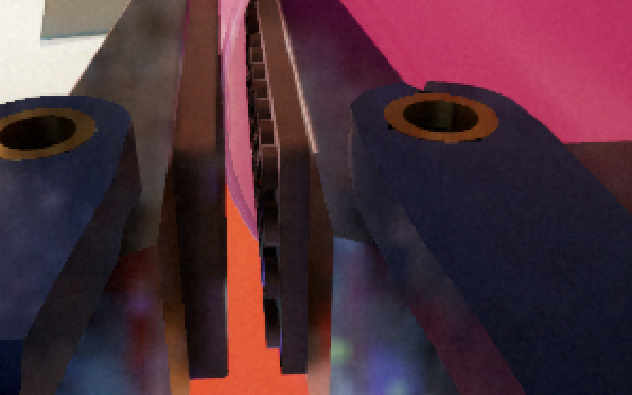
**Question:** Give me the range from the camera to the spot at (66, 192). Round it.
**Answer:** Seen from the camera, the spot at (66, 192) lies at a depth of 0.03 m.

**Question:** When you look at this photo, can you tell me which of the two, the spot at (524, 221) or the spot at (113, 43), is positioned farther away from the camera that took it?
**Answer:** When the spot at (524, 221) and the spot at (113, 43) are compared by camera distance, the farther is the spot at (113, 43).

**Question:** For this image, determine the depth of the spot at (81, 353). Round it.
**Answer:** The range from the camera to the spot at (81, 353) is 0.04 m.

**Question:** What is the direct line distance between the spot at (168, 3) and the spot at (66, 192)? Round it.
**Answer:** The segment joining the spot at (168, 3) and the spot at (66, 192) has a length of 0.04 m.

